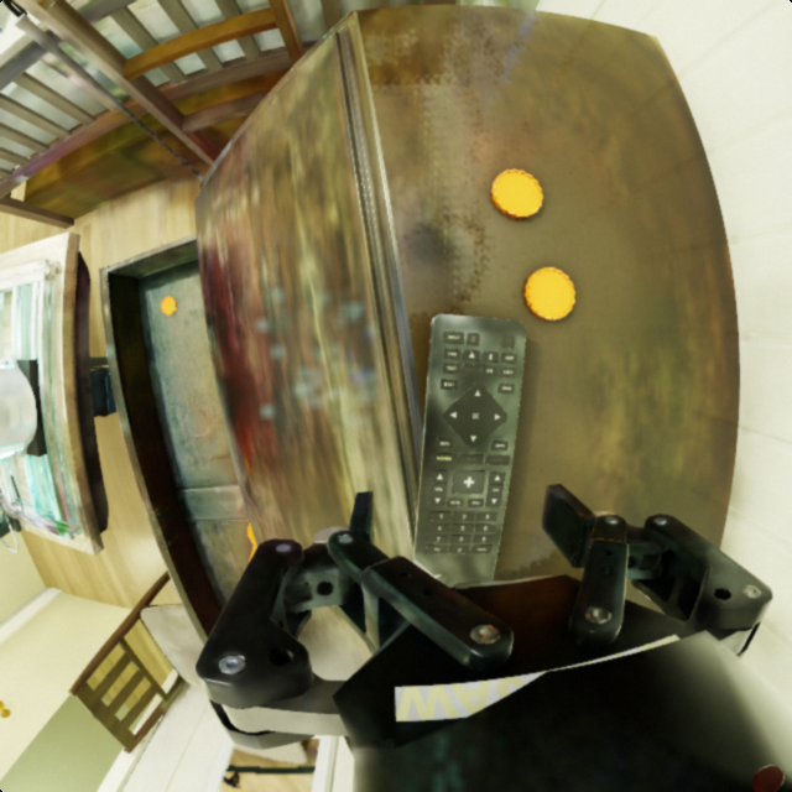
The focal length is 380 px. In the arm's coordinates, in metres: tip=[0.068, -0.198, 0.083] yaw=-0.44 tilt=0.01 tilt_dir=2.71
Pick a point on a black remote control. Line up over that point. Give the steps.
Black remote control: at (485, 369)
Where the gripper would land: (446, 472)
Gap right in the picture ≈ 0.019 m
Gap up in the picture ≈ 0.055 m
Picture right, in the arm's axes = (cos(yaw), sin(yaw)) = (cos(-0.44), sin(-0.44)) = (0.905, -0.426)
Picture up, in the arm's axes = (-sin(yaw), cos(yaw)) = (0.426, 0.905)
Move = gap right × picture right + gap up × picture up = 0.019 × (0.905, -0.426) + 0.055 × (0.426, 0.905) = (0.041, 0.042) m
Goal = tip + move = (0.068, -0.198) + (0.041, 0.042) = (0.109, -0.156) m
Distance to move = √(0.041² + 0.042²) = 0.059 m
Lined up to begin with (within 0.02 m)? 0.059 ≥ 0.02, so no
